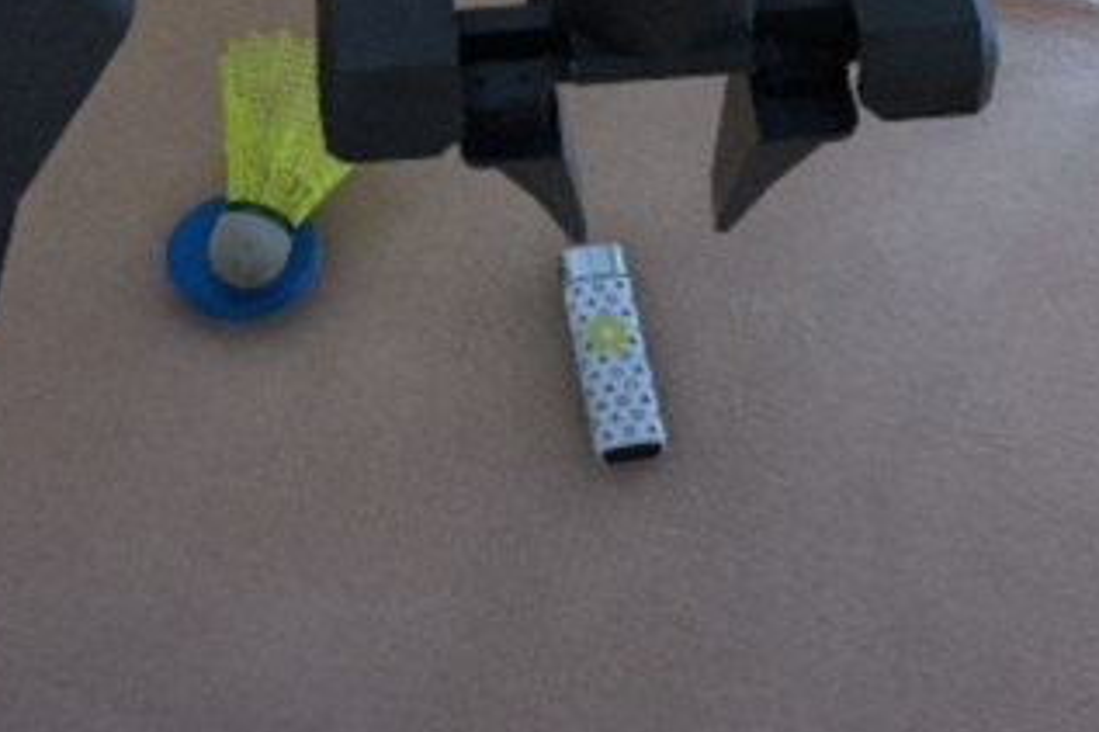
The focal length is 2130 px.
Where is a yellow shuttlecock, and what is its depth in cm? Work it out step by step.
Pixel: (265, 223)
Opposite edges: (276, 277), (290, 35)
Apparent span = √((290 − 276)² + (277 − 35)²) = 242 px
Actual span ≈ 8.3 cm
Distance = focal length × actual span ÷ apparent span = 2130 × 8.3 ÷ 242 = 73.1 cm
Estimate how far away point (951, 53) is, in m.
0.58
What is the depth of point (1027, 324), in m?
0.72
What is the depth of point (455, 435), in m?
0.70
